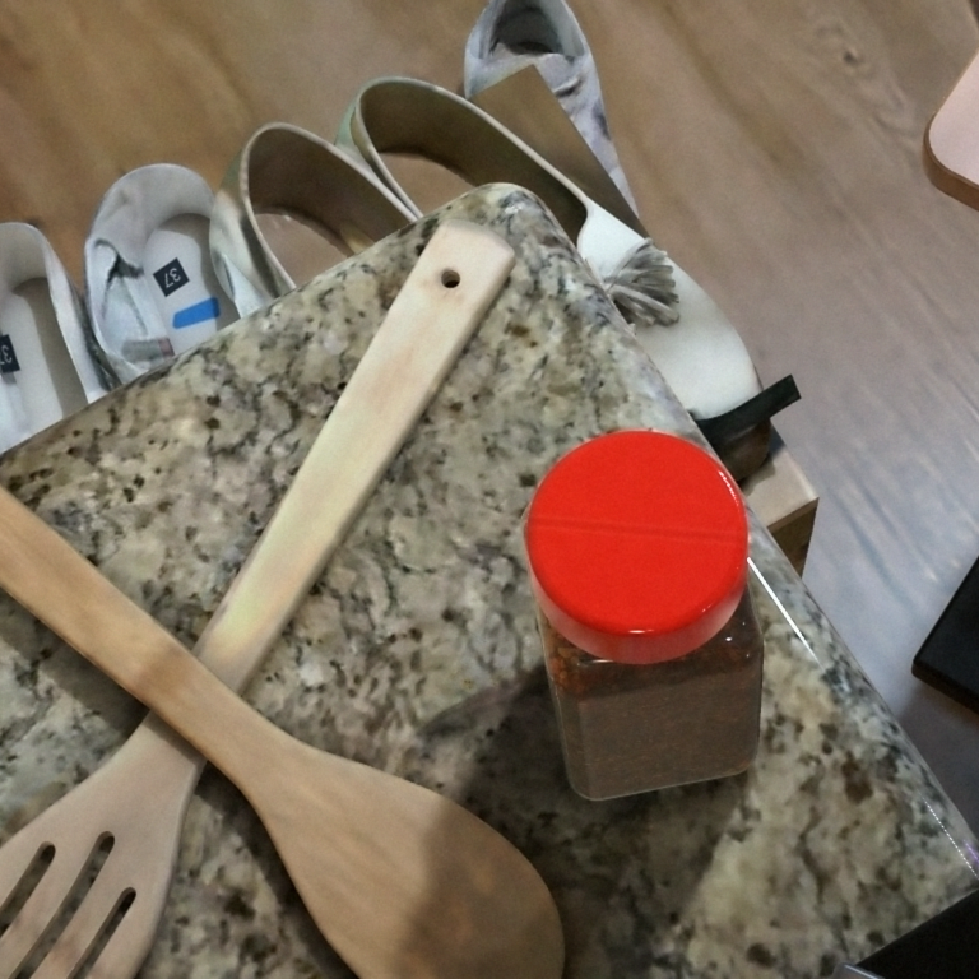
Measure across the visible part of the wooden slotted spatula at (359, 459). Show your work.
Real span ≈ 2.4 cm
Endpoints: (318, 433), (383, 474)
Apparent span = √((383 - 318)² + (474 - 433)²) = 77 px
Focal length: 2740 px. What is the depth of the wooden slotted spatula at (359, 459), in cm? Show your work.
Depth = focal length · real span / apparent span = 2740 · 2.4 / 77 = 85.4 cm
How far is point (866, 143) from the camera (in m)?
1.832
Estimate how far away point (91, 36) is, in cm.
191.6
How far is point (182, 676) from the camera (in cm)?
81.8
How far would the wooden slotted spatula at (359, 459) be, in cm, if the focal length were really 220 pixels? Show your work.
Depth = focal length · real span / apparent span = 220 · 2.4 / 77 = 6.9 cm
